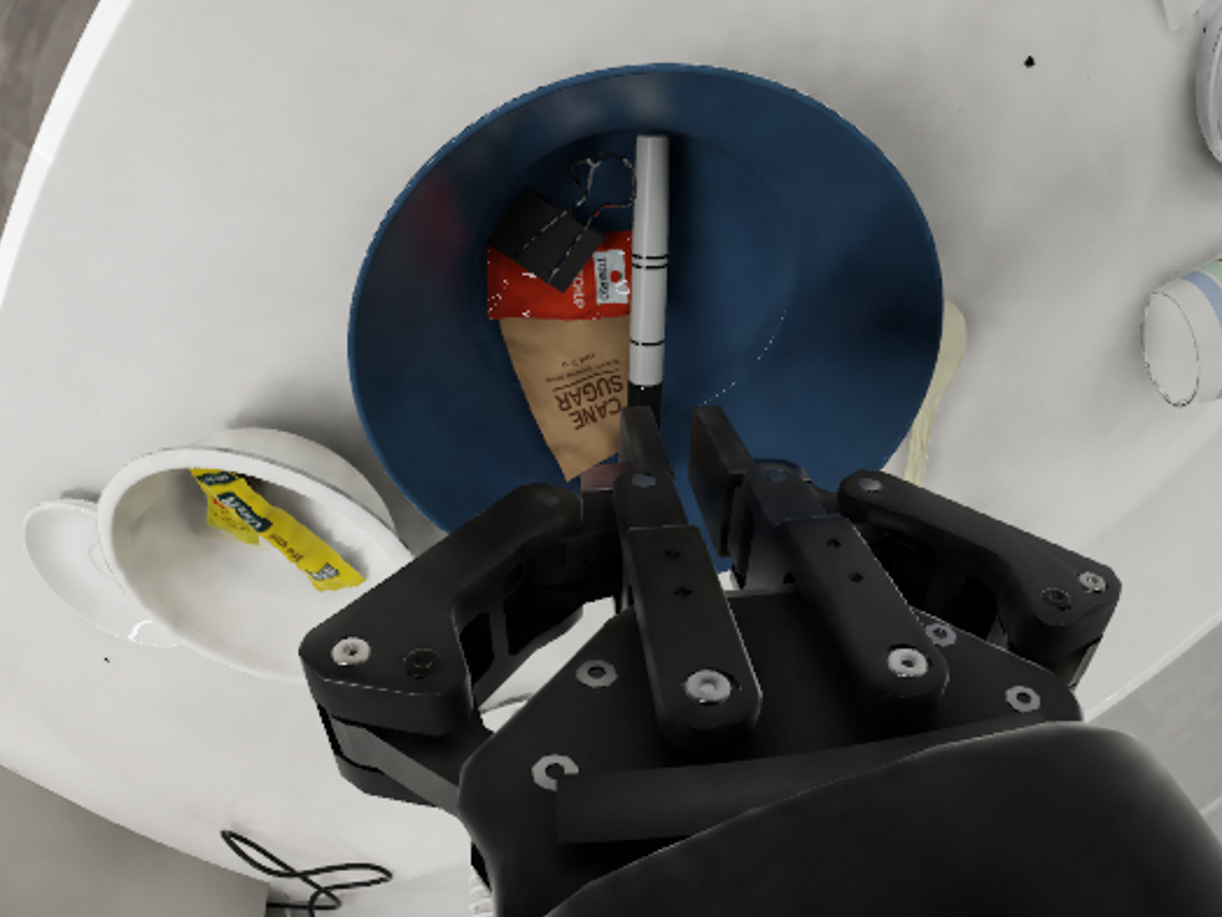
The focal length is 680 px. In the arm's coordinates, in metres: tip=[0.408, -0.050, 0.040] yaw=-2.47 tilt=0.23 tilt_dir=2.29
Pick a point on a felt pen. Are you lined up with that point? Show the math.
Felt pen: pixel (656, 208)
Where the gripper would land: (641, 329)
Offset right in the picture ≈ 0.003 m
Offset up in the picture ≈ 0.040 m
Picture right, in the arm's axes = (cos(yaw), sin(yaw)) = (cos(-2.47), sin(-2.47)) = (-0.783, -0.622)
Picture up, in the arm's axes = (-sin(yaw), cos(yaw)) = (0.622, -0.783)
Move = offset right * picture right + offset up * picture up = 0.003 * (-0.783, -0.622) + 0.040 * (0.622, -0.783) = (0.023, -0.033) m
New position = tip + move = (0.408, -0.050) + (0.023, -0.033) = (0.431, -0.083) m
Distance to move = sqrt(0.023^2 + (-0.033)^2) = 0.040 m
Lined up (within 0.02 m)? 0.040 >= 0.02, so no
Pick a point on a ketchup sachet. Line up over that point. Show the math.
Ketchup sachet: pixel (609, 260)
Where the gripper would land: (641, 329)
Offset right in the picture ≈ -0.010 m
Offset up in the picture ≈ 0.017 m
Picture right, in the arm's axes = (cos(yaw), sin(yaw)) = (cos(-2.47), sin(-2.47)) = (-0.783, -0.622)
Picture up, in the arm's axes = (-sin(yaw), cos(yaw)) = (0.622, -0.783)
Move = offset right * picture right + offset up * picture up = -0.010 * (-0.783, -0.622) + 0.017 * (0.622, -0.783) = (0.018, -0.007) m
New position = tip + move = (0.408, -0.050) + (0.018, -0.007) = (0.426, -0.057) m
Distance to move = sqrt(0.018^2 + (-0.007)^2) = 0.019 m
Lined up to begin with (within 0.02 m)? 0.019 < 0.02, so yes
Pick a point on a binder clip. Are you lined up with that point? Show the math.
Binder clip: pixel (553, 234)
Where the gripper would land: (641, 329)
Offset right in the picture ≈ -0.028 m
Offset up in the picture ≈ 0.027 m
Picture right, in the arm's axes = (cos(yaw), sin(yaw)) = (cos(-2.47), sin(-2.47)) = (-0.783, -0.622)
Picture up, in the arm's axes = (-sin(yaw), cos(yaw)) = (0.622, -0.783)
Move = offset right * picture right + offset up * picture up = -0.028 * (-0.783, -0.622) + 0.027 * (0.622, -0.783) = (0.039, -0.004) m
New position = tip + move = (0.408, -0.050) + (0.039, -0.004) = (0.447, -0.054) m
Distance to move = sqrt(0.039^2 + (-0.004)^2) = 0.039 m
Lined up (within 0.02 m)? 0.039 >= 0.02, so no
